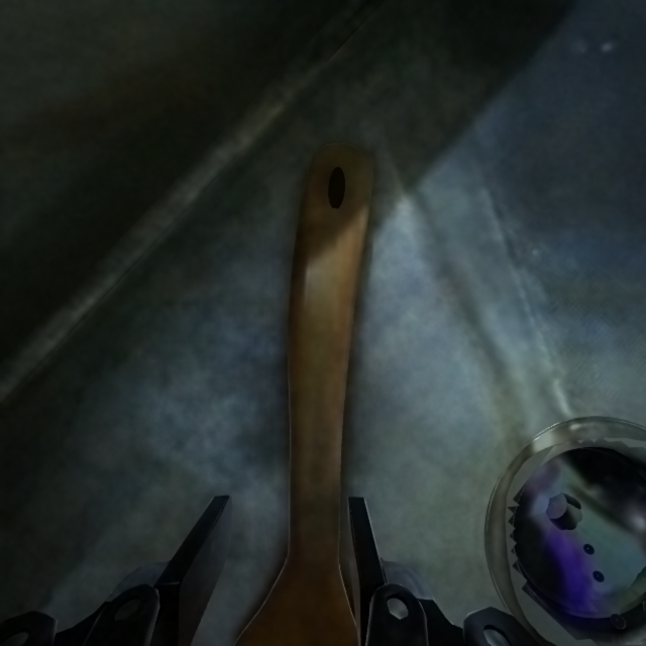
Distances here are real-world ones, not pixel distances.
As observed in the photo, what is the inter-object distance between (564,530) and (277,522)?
163 mm

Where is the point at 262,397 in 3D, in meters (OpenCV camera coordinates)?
(-0.030, 0.037, 0.122)

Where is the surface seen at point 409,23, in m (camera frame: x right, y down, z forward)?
(0.048, -0.167, 0.136)

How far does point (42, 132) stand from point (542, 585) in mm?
288

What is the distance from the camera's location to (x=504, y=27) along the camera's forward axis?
0.448 feet

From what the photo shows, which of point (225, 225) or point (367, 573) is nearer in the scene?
point (367, 573)

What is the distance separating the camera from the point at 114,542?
11.7 centimetres

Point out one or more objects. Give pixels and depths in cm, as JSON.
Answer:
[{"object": "wooden spatula", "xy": [314, 370], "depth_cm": 10.6}]

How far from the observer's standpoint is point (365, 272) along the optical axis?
12.7 cm

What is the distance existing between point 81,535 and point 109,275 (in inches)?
4.99

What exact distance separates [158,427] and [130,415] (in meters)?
0.01

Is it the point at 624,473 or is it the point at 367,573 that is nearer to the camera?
the point at 367,573

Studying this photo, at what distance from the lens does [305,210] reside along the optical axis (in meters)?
0.12

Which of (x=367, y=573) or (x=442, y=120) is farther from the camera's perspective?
(x=442, y=120)

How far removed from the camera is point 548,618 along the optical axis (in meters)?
0.12

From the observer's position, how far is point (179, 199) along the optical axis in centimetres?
12.6

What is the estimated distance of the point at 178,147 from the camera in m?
0.11

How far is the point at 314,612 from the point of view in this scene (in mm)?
106
